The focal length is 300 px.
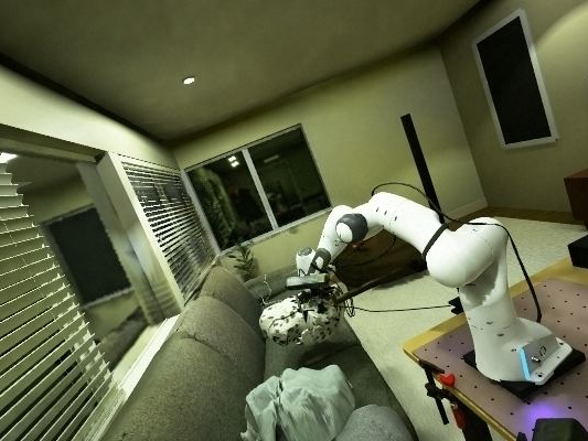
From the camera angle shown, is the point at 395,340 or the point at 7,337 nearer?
the point at 7,337

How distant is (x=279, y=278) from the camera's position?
295.5cm

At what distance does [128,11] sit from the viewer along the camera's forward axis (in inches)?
53.53

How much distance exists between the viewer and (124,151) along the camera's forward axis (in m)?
2.22

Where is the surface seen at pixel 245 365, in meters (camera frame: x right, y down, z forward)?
(-0.270, 0.799, 1.624)

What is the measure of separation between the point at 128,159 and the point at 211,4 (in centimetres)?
129.5

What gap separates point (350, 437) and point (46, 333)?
1.07 m

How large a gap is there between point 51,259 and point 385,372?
2.01m

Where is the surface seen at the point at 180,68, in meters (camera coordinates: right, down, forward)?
(-0.809, -1.071, 2.076)

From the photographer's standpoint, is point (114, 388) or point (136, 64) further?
point (136, 64)

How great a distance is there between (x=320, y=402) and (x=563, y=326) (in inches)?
29.77

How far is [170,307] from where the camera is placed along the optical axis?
2099mm

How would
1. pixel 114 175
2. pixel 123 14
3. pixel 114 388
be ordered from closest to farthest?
pixel 114 388 → pixel 123 14 → pixel 114 175

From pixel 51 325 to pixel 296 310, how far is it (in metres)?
0.98

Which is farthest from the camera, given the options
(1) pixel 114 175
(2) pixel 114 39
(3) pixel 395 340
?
(3) pixel 395 340

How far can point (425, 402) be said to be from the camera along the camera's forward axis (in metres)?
1.70

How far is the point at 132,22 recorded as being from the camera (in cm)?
144.1

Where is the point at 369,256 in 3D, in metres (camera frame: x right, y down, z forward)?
(0.764, 0.373, 3.104)

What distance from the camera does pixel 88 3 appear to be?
1225mm

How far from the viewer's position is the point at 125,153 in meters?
2.22

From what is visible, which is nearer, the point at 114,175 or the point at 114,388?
the point at 114,388

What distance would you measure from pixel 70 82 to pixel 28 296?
135.4cm

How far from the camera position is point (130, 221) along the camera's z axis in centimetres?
200.6
